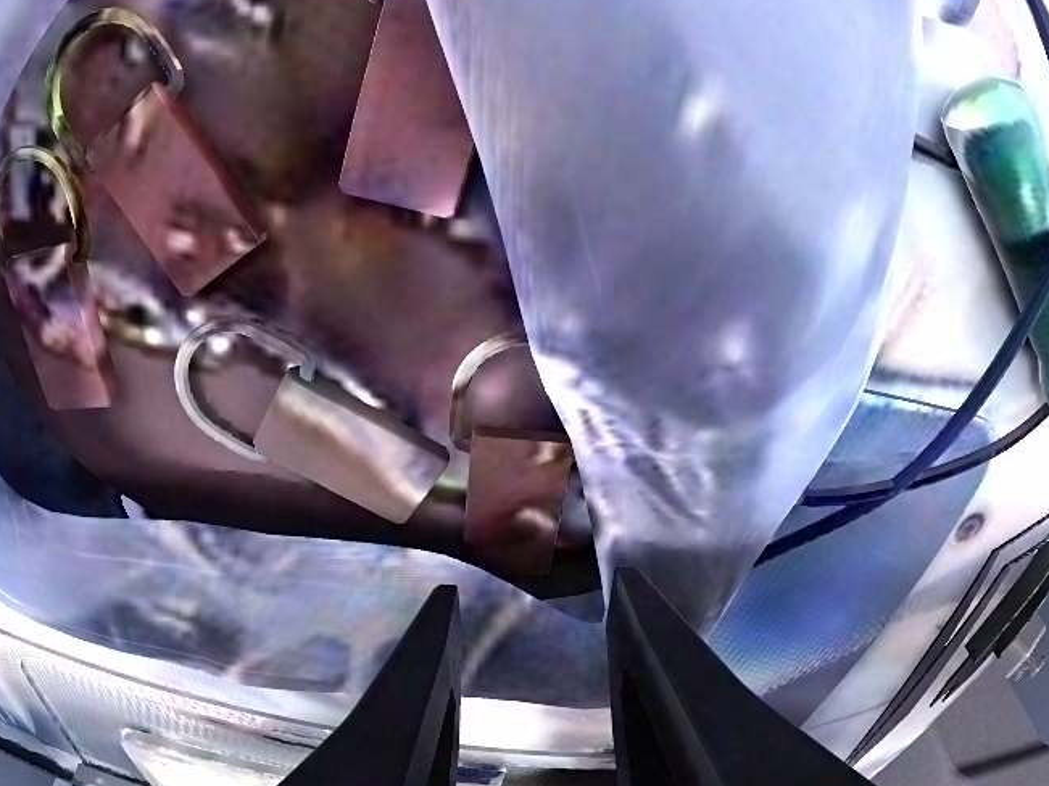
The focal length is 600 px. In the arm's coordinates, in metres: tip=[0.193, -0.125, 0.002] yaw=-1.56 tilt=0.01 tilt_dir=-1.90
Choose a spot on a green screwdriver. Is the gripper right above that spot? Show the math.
Green screwdriver: pixel (1004, 126)
Going straight down, the gripper lands at: (531, 537)
Gap right in the picture ≈ 0.081 m
Gap up in the picture ≈ 0.076 m
Picture right, in the arm's axes = (cos(yaw), sin(yaw)) = (cos(-1.56), sin(-1.56)) = (0.011, -1.000)
Picture up, in the arm's axes = (-sin(yaw), cos(yaw)) = (1.000, 0.011)
Move = gap right × picture right + gap up × picture up = 0.081 × (0.011, -1.000) + 0.076 × (1.000, 0.011) = (0.077, -0.080) m
Goal = tip + move = (0.193, -0.125) + (0.077, -0.080) = (0.270, -0.205) m
Distance to move = √(0.077² + (-0.080)²) = 0.111 m
Lined up (within 0.02 m)? 0.111 ≥ 0.02, so no
